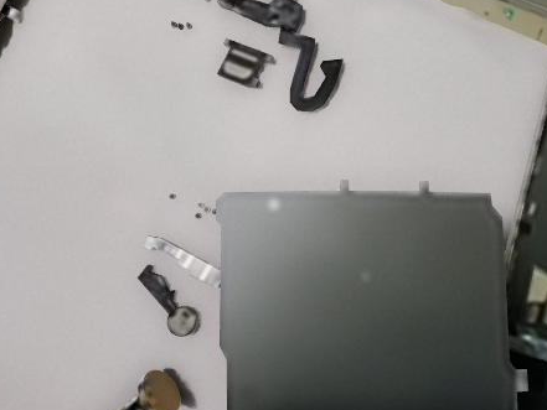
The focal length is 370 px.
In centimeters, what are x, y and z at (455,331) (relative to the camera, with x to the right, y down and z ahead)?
(4.4, 3.0, 8.0)

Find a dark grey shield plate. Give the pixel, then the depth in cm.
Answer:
(321, 406), 8.5 cm

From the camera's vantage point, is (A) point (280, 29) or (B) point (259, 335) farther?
(A) point (280, 29)

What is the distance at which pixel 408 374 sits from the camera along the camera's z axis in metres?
0.082

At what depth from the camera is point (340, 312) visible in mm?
86

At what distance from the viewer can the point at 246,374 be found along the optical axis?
90mm

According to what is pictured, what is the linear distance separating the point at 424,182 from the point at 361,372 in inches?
1.85

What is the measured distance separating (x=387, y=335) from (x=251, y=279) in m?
0.035

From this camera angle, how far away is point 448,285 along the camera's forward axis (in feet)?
0.266

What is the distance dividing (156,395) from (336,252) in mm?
79

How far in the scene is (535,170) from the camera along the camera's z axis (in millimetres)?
114

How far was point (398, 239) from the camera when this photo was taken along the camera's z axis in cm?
8.4

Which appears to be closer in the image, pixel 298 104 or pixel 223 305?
pixel 223 305

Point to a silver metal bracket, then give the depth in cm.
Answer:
(200, 268), 13.8 cm

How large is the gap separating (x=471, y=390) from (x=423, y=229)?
3.9 cm

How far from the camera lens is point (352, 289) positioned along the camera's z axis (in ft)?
0.282

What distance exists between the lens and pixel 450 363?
8.0 cm

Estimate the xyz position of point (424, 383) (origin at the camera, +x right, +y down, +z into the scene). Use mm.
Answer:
(37, 41, 81)
